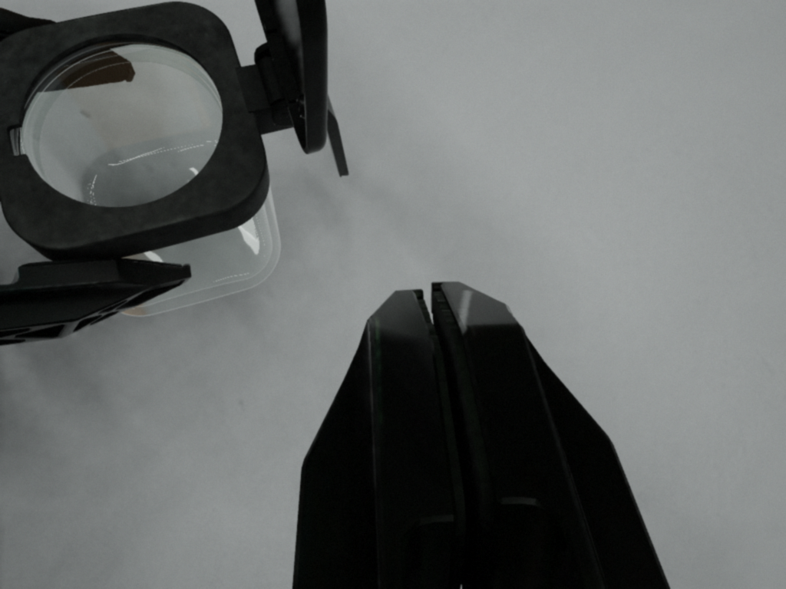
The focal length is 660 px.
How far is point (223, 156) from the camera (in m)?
0.193
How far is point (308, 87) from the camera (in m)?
0.143
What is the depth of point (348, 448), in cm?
7.3
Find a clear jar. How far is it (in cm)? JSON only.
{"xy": [100, 156], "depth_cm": 26.7}
